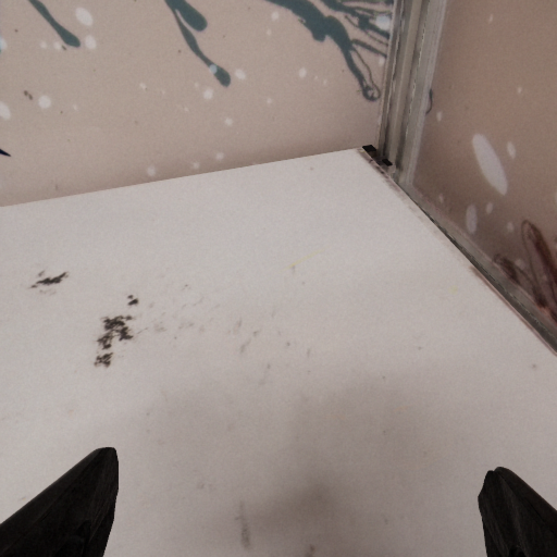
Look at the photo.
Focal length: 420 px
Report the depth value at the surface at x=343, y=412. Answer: around 25.0 centimeters
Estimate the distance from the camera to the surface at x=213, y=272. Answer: around 34.7 centimeters
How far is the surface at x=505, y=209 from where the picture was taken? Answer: around 38.3 centimeters
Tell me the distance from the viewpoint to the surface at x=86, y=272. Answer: around 35.3 centimeters
